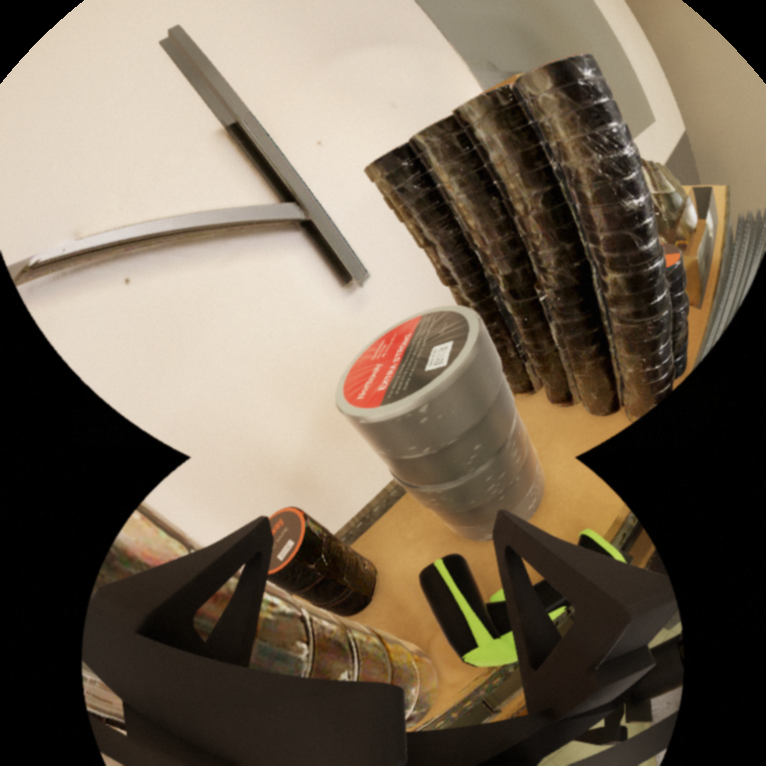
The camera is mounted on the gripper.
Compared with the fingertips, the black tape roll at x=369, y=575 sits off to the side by 2 cm left.
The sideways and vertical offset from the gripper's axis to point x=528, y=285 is 16 cm right and 9 cm up.
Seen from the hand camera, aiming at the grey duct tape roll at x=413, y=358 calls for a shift up.
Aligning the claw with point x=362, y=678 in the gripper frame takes 2 cm left and 18 cm down.
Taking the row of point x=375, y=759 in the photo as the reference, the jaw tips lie above it.
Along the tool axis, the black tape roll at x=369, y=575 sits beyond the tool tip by 20 cm.
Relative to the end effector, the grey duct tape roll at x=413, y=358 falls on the right.
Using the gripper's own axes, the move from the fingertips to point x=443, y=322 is 5 cm right, 5 cm up and 20 cm forward.
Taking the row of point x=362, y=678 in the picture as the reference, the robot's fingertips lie above it.
